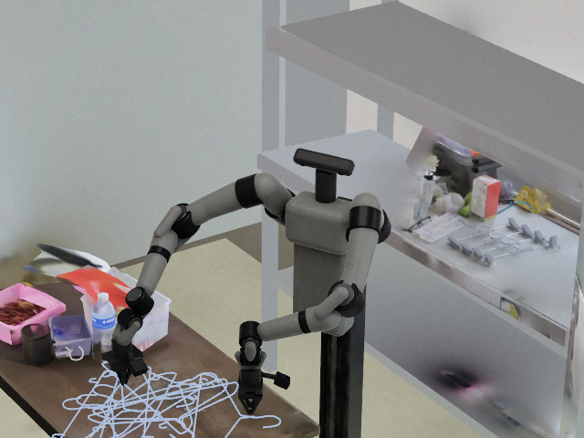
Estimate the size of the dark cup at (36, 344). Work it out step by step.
Physical span ≈ 12.7 cm
Edge pixels: (36, 323), (36, 364)
Apparent span = 364 − 323 = 41 px
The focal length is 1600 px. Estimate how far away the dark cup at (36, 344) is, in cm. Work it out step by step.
Depth = focal length × physical span / apparent span = 1600 × 12.7 / 41 = 495.6 cm
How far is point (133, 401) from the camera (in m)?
4.536
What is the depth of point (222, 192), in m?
4.507
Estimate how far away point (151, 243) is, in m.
4.521
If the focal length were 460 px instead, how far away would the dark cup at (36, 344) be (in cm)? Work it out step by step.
Depth = focal length × physical span / apparent span = 460 × 12.7 / 41 = 142.5 cm
